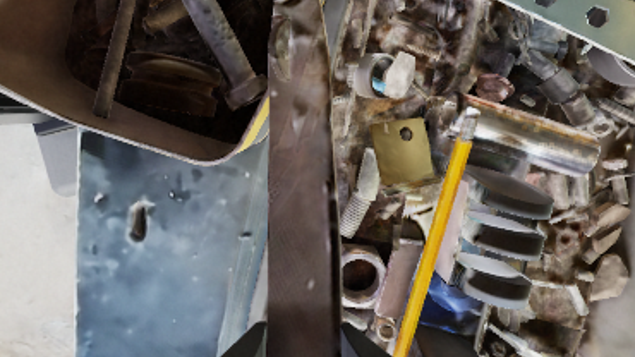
Question: the depth at the long rusty bolt at pixel x=206, y=24 (millimeters)?
Answer: 195

Question: Find the real distance, not the image one, between the long rusty bolt at pixel x=206, y=24 and the small brass plate at pixel x=390, y=146. Report lengths in millimeters.
Answer: 125

Question: please estimate depth for the small brass plate at pixel x=390, y=146
Report lengths in millimeters.
Answer: 244

